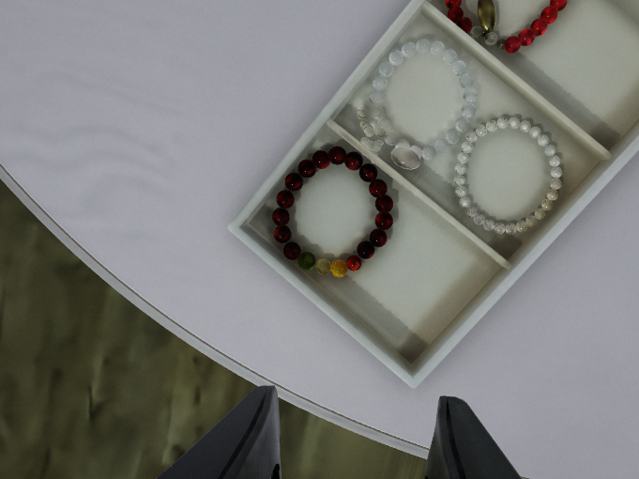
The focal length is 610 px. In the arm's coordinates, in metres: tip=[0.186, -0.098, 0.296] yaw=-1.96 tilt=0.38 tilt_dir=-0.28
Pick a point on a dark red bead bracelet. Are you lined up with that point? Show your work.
Dark red bead bracelet: pixel (367, 248)
Going straight down, the gripper lands at: (392, 247)
Offset right in the image ≈ -0.014 m
Offset up in the image ≈ 0.000 m
Image right, in the arm's axes = (cos(yaw), sin(yaw)) = (cos(-1.96), sin(-1.96)) = (-0.379, -0.925)
Image up, in the arm's axes = (-sin(yaw), cos(yaw)) = (0.925, -0.379)
Move = offset right × image right + offset up × image up = -0.014 × (-0.379, -0.925) + 0.000 × (0.925, -0.379) = (0.005, 0.013) m
Target = tip + move = (0.186, -0.098) + (0.005, 0.013) = (0.191, -0.085) m
Distance to move = √(0.005² + 0.013²) = 0.014 m
Lined up (within 0.02 m)? 0.014 < 0.02, so yes
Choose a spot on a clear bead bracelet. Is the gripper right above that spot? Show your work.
Clear bead bracelet: pixel (407, 156)
Going straight down, the gripper lands at: (392, 247)
Offset right in the image ≈ 0.006 m
Offset up in the image ≈ 0.051 m
Image right, in the arm's axes = (cos(yaw), sin(yaw)) = (cos(-1.96), sin(-1.96)) = (-0.379, -0.925)
Image up, in the arm's axes = (-sin(yaw), cos(yaw)) = (0.925, -0.379)
Move = offset right × image right + offset up × image up = 0.006 × (-0.379, -0.925) + 0.051 × (0.925, -0.379) = (0.045, -0.025) m
Target = tip + move = (0.186, -0.098) + (0.045, -0.025) = (0.231, -0.123) m
Distance to move = √(0.045² + (-0.025)²) = 0.051 m
Lined up (within 0.02 m)? 0.051 ≥ 0.02, so no
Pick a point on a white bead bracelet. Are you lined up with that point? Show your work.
White bead bracelet: pixel (480, 132)
Going straight down, the gripper lands at: (392, 247)
Offset right in the image ≈ 0.045 m
Offset up in the image ≈ 0.065 m
Image right, in the arm's axes = (cos(yaw), sin(yaw)) = (cos(-1.96), sin(-1.96)) = (-0.379, -0.925)
Image up, in the arm's axes = (-sin(yaw), cos(yaw)) = (0.925, -0.379)
Move = offset right × image right + offset up × image up = 0.045 × (-0.379, -0.925) + 0.065 × (0.925, -0.379) = (0.043, -0.066) m
Target = tip + move = (0.186, -0.098) + (0.043, -0.066) = (0.229, -0.164) m
Distance to move = √(0.043² + (-0.066)²) = 0.079 m
Lined up (within 0.02 m)? 0.079 ≥ 0.02, so no
